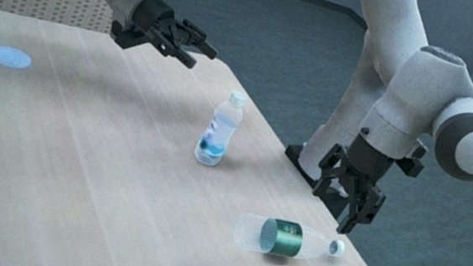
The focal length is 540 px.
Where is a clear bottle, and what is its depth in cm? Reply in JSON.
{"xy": [278, 240], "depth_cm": 95.6}
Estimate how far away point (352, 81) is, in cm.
120.6
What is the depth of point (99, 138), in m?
1.020
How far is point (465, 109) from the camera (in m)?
0.768
